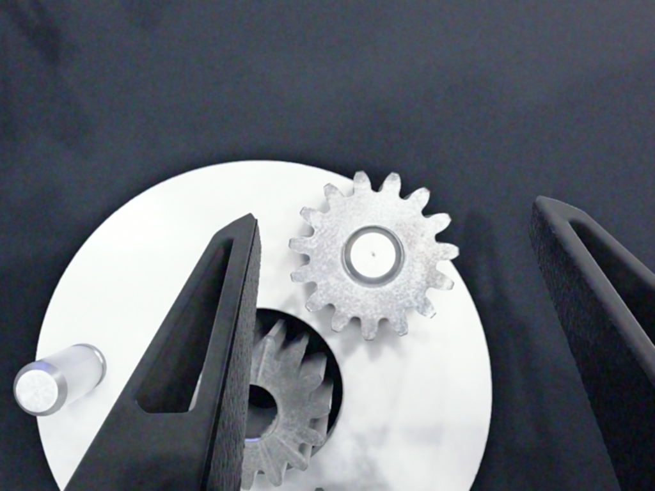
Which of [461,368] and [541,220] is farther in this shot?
[461,368]

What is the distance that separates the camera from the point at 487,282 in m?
0.171

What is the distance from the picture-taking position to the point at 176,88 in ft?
0.567

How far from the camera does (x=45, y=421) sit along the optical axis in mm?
170

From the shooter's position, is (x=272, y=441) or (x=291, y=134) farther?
(x=291, y=134)

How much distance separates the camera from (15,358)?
0.178 meters

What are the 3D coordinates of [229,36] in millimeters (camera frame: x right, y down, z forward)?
(-30, -64, 171)

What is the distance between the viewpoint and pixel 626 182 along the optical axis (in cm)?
16.8

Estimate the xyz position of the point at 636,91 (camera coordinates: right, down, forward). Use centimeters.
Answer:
(9.2, -4.6, 16.7)

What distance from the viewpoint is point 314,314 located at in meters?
0.165

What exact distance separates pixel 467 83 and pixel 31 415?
0.560 ft

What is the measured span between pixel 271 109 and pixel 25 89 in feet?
0.253

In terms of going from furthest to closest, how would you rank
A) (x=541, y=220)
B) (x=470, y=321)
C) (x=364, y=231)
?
(x=470, y=321) > (x=364, y=231) > (x=541, y=220)

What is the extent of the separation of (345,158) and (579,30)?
3.11 inches

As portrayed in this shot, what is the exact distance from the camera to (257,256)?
11.4 cm

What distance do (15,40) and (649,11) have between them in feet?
0.630

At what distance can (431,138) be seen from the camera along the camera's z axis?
0.170 metres

